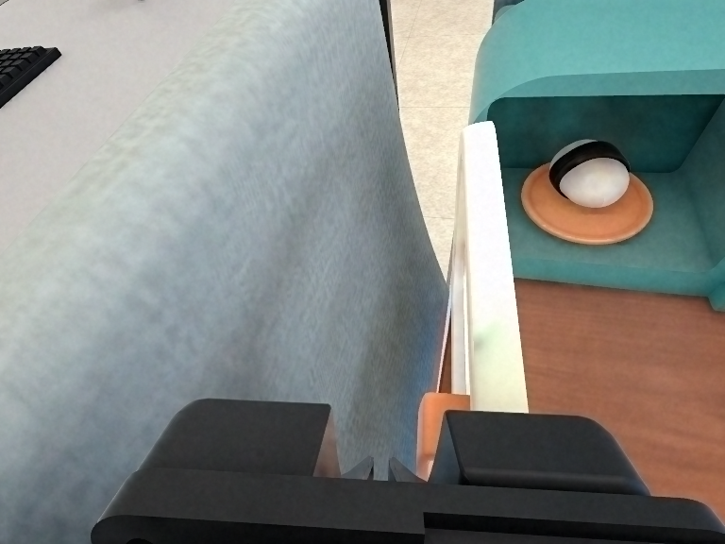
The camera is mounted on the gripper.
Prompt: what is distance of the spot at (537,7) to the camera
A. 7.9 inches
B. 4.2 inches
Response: A. 7.9 inches

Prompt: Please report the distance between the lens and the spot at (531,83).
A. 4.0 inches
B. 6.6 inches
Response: B. 6.6 inches

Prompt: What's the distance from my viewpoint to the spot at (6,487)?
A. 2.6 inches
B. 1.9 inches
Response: A. 2.6 inches

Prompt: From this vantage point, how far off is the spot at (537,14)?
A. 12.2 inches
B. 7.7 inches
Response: B. 7.7 inches

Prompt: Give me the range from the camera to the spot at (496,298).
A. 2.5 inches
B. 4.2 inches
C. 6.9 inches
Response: B. 4.2 inches

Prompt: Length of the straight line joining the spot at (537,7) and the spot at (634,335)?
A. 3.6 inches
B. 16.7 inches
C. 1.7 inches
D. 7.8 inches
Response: D. 7.8 inches

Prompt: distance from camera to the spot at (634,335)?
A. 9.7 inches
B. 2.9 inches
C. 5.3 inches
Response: A. 9.7 inches

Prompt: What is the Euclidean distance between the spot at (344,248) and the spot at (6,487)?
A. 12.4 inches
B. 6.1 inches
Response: B. 6.1 inches

